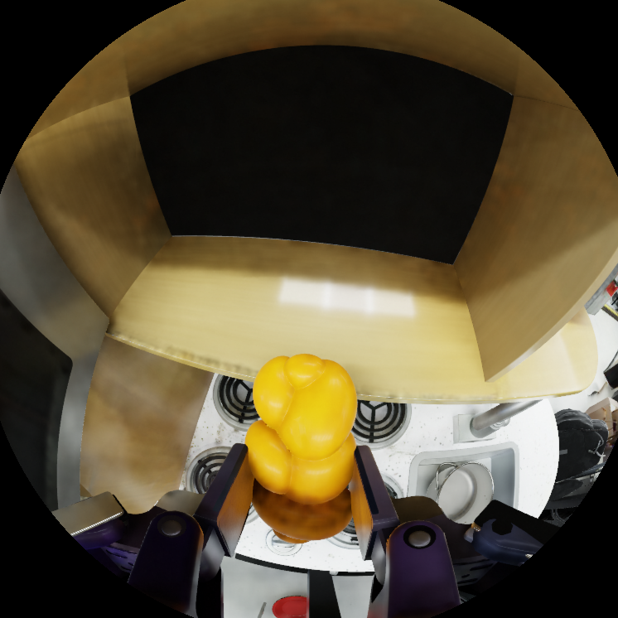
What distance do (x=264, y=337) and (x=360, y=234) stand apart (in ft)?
0.393

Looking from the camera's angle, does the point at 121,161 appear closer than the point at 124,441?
Yes

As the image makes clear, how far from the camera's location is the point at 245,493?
55 mm

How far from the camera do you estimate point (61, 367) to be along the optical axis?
82 mm

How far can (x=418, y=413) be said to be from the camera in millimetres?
328

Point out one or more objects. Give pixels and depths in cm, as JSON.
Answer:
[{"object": "lumpy orange toy", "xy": [314, 427], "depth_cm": 6.2}]

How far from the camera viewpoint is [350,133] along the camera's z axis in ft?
0.403

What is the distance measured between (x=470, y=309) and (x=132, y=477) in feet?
1.275

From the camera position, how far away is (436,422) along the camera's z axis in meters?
0.314

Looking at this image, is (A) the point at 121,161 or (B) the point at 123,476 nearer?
(A) the point at 121,161

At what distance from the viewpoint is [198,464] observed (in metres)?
0.270

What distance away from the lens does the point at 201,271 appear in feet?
0.601

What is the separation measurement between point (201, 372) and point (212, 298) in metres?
0.225

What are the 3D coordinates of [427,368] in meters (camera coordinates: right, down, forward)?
(0.074, 0.037, 0.127)

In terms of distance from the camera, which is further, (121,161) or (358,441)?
(358,441)

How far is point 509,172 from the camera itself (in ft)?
0.304

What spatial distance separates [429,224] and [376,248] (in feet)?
0.177

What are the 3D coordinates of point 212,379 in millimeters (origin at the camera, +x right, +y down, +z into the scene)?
(-172, 125, 370)
